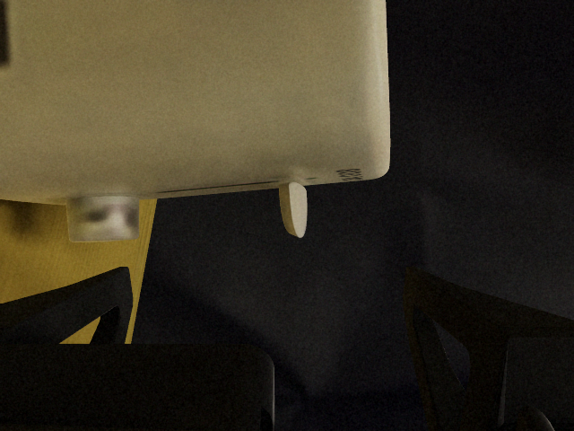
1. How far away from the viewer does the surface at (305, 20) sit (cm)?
Close to 17 cm.
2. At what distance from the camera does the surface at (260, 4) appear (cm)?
I'd estimate 17 cm.
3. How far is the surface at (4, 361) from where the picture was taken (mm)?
Maybe 107 mm.
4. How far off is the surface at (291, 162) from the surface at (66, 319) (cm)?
Close to 9 cm.
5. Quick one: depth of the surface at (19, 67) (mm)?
Its depth is about 181 mm.
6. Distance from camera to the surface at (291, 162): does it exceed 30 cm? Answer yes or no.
No
